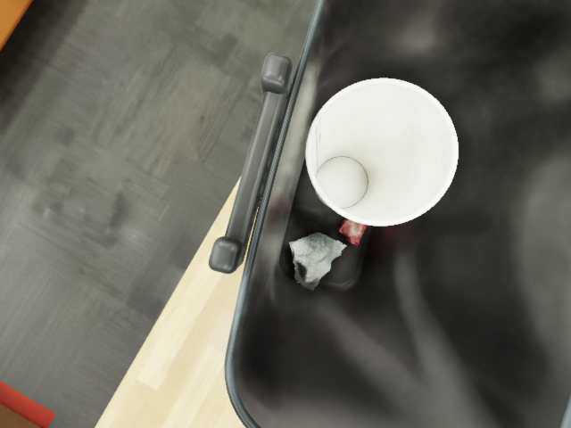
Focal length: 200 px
nearer the camera? the crumpled paper at (318,257) or the white bowl at (393,130)
Answer in a sentence. -> Between the crumpled paper at (318,257) and the white bowl at (393,130), the lens is nearest to the white bowl.
the depth at point (279,58)? Answer in a sentence. -> Point (279,58) sits 6.6 centimetres from the camera.
Can you tell how far point (392,94) is from the camera? Answer in a sentence. -> Point (392,94) is at a depth of 12.7 centimetres.
Could you estimate how far point (463,209) is from the camera? Answer in a sentence. -> Point (463,209) has a depth from the camera of 12.6 centimetres.
Give the depth of point (53,249) relative to the camera. Answer in a sentence. -> Point (53,249) appears at a camera distance of 95.6 centimetres.
Tell me how far into the scene point (213,56) sits, measured from the camera. Answer in a sentence. -> Looking through the camera, point (213,56) is about 97.1 centimetres away.
Depth of point (92,102) from the viewer? Answer in a sentence. -> From the lens, point (92,102) is about 96.8 centimetres away.
What depth would a depth sensor at the camera report for point (92,257)? Answer in a sentence. -> The depth of point (92,257) is 95.5 centimetres.
